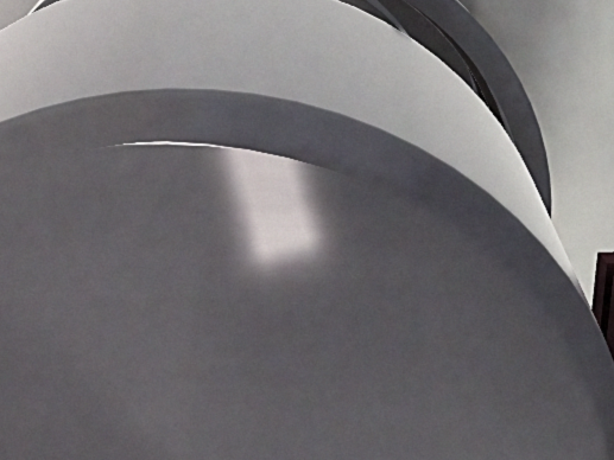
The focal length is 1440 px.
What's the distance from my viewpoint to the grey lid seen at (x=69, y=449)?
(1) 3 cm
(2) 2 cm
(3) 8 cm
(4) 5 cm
(3) 8 cm

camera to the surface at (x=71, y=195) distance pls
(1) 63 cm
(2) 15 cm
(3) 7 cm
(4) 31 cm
(3) 7 cm

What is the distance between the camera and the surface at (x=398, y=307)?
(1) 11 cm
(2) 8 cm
(2) 8 cm

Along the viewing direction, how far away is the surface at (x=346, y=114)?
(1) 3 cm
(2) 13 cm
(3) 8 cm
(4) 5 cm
(3) 8 cm

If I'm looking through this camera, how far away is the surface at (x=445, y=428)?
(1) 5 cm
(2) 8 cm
(2) 8 cm

